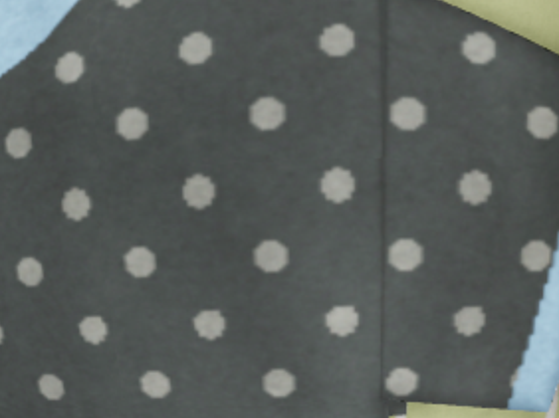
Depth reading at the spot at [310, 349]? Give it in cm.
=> 15.5 cm
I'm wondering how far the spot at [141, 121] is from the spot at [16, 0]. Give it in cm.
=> 5.4 cm
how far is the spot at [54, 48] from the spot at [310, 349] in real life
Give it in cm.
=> 10.9 cm
